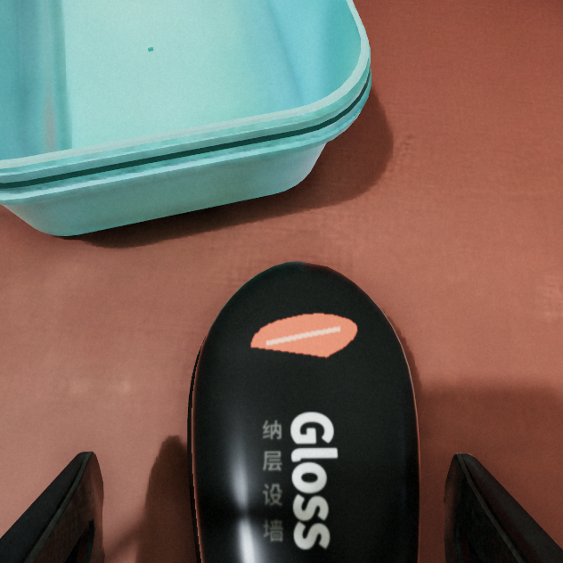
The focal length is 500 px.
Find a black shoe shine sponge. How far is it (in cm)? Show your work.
Pixel: (265, 418)
Edges: (188, 414), (417, 414)
Span in pixels = 417 - 188 = 229 px
Real span ≈ 5.1 cm
Distance = focal length * real span / span in pixels = 500 * 5.1 / 229 = 11.1 cm
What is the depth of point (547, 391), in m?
0.143
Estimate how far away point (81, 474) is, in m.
0.096
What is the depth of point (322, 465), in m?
0.103
